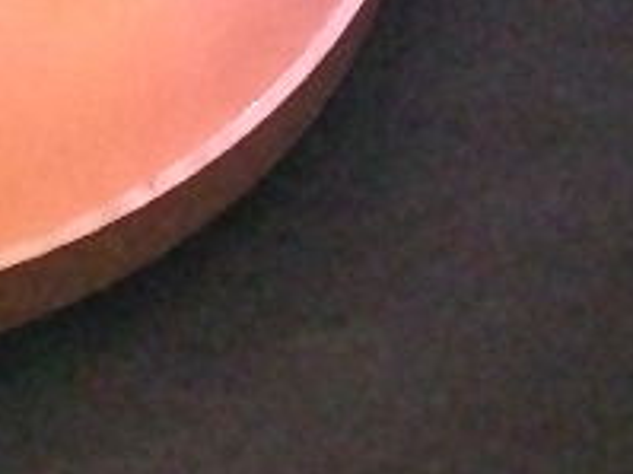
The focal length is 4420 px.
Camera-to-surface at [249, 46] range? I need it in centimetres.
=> 36.6
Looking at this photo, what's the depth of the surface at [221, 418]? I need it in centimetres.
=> 36.7
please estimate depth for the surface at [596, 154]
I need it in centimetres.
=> 38.7
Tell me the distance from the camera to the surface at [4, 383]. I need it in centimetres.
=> 36.9
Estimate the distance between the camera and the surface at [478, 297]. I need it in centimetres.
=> 37.6
